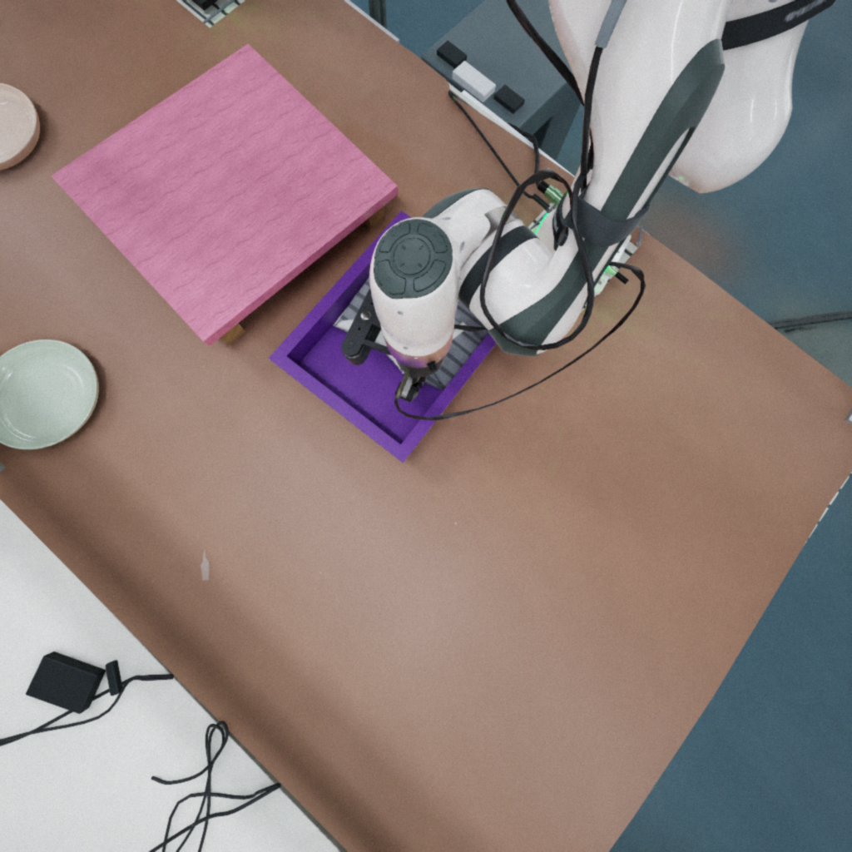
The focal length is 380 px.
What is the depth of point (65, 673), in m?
0.602
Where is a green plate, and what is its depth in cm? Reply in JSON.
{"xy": [47, 409], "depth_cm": 67.9}
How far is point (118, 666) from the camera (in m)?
0.622
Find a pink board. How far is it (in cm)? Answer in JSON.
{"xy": [245, 199], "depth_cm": 67.9}
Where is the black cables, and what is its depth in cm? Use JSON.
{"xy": [166, 841], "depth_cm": 58.1}
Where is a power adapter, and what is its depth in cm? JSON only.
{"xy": [56, 681], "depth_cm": 59.9}
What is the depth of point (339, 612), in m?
0.647
